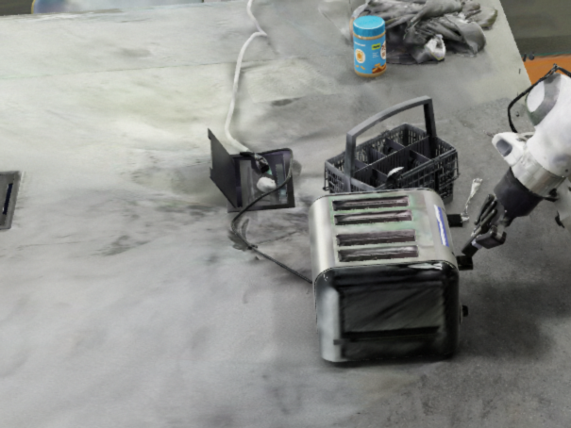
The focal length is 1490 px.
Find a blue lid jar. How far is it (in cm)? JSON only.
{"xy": [364, 50], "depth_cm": 337.9}
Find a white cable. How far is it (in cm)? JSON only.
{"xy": [229, 137], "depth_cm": 315.4}
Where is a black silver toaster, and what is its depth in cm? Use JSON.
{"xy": [411, 309], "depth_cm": 248.6}
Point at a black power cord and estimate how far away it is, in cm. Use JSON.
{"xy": [259, 160], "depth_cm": 310.2}
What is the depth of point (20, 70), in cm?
352.1
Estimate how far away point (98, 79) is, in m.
3.462
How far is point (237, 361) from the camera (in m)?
2.570
